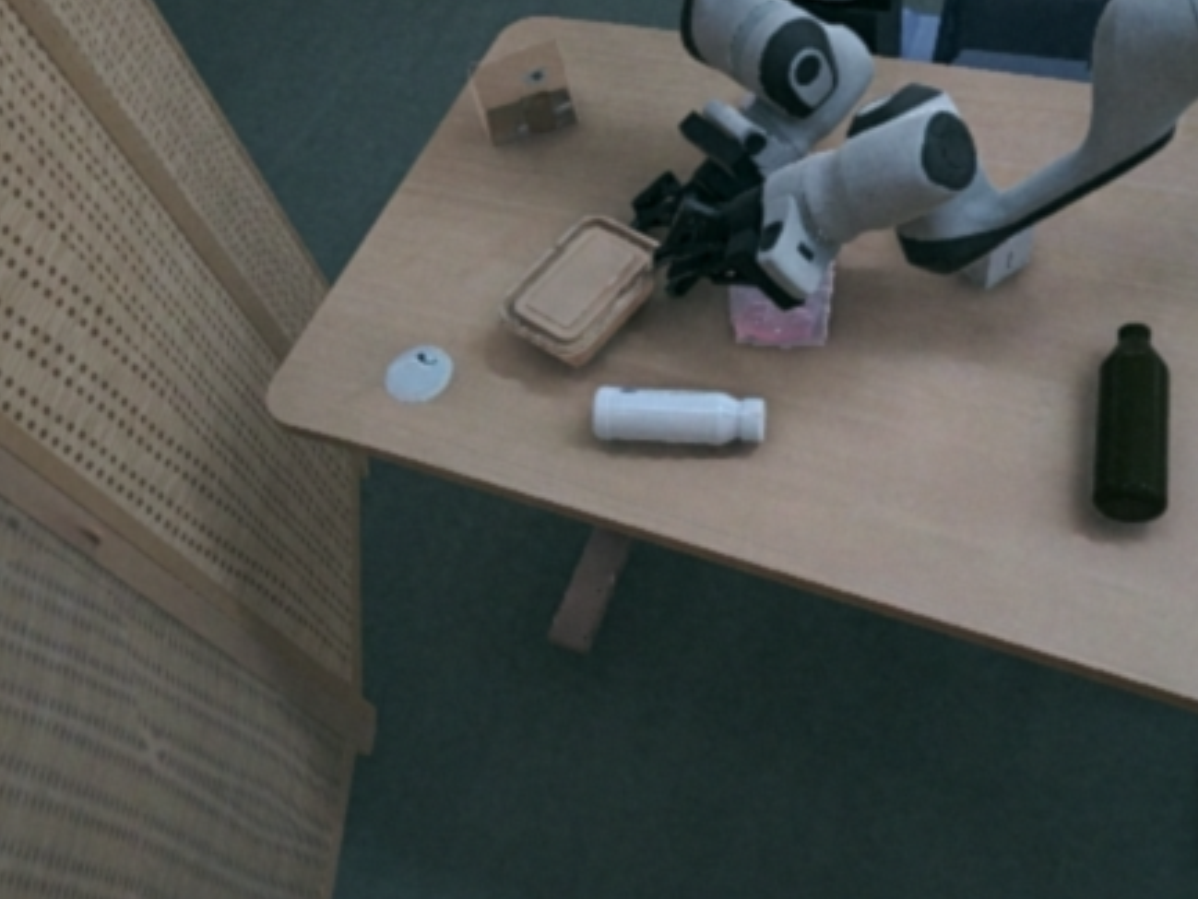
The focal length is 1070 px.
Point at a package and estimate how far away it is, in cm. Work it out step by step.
Location: (524, 84)
Edge pixels: (478, 107), (569, 80)
Apparent span = √((569 - 478)² + (107 - 80)²) = 95 px
Real span ≈ 11.9 cm
Depth = focal length × real span / apparent span = 1070 × 11.9 / 95 = 134.0 cm
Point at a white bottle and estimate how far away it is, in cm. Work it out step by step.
Location: (637, 416)
Edge pixels: (592, 411), (740, 419)
Apparent span = √((740 - 592)² + (419 - 411)²) = 148 px
Real span ≈ 14.8 cm
Depth = focal length × real span / apparent span = 1070 × 14.8 / 148 = 107.0 cm
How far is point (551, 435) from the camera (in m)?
1.120
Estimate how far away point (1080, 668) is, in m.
0.905
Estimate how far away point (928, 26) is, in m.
1.909
